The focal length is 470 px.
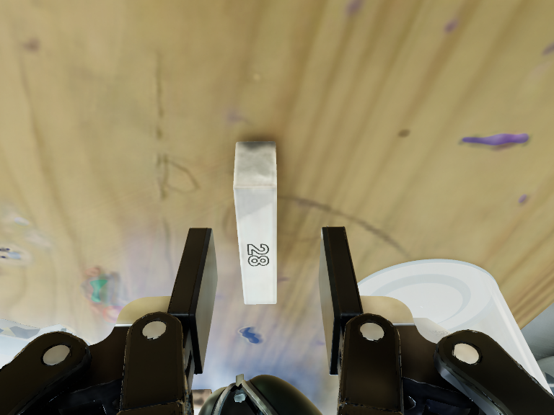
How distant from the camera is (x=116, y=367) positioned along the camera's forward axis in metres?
0.100

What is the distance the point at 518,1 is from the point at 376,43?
4.2 cm

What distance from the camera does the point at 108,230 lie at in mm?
212

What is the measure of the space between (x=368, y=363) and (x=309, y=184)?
0.107 meters

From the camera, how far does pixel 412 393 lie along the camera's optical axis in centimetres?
9.9

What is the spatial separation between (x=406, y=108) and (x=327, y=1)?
4.9cm

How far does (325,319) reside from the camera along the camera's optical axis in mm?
129

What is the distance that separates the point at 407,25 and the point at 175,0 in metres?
0.070

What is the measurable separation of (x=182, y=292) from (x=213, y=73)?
2.98 inches

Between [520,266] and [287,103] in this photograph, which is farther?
[520,266]

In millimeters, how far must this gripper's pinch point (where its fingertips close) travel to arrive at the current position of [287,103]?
53

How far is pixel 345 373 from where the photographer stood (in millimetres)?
92

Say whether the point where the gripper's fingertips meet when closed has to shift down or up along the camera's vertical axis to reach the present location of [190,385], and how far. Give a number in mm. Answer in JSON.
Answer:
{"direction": "down", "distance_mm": 29}

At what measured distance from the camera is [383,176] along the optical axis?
190 mm

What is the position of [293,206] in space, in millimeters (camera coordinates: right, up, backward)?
(7, 0, -202)

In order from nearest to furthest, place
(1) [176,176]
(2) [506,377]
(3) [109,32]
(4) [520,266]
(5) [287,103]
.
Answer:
(2) [506,377], (3) [109,32], (5) [287,103], (1) [176,176], (4) [520,266]

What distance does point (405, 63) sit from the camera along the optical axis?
153mm

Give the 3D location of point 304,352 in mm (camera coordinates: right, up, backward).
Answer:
(18, -94, -306)

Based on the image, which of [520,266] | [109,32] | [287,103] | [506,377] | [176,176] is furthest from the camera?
[520,266]

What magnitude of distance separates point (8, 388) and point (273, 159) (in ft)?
0.348

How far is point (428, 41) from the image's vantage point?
147 millimetres

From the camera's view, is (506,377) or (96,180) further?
(96,180)

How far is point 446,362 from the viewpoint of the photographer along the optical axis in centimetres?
9.4

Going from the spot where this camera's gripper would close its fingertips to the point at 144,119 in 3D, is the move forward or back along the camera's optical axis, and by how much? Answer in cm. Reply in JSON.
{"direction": "forward", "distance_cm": 2.1}

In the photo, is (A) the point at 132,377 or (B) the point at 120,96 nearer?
(A) the point at 132,377

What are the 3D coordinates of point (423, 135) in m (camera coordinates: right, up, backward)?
(0.054, 0.027, -0.175)

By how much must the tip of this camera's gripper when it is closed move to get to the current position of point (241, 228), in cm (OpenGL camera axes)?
(-1.0, 0.6, -2.7)
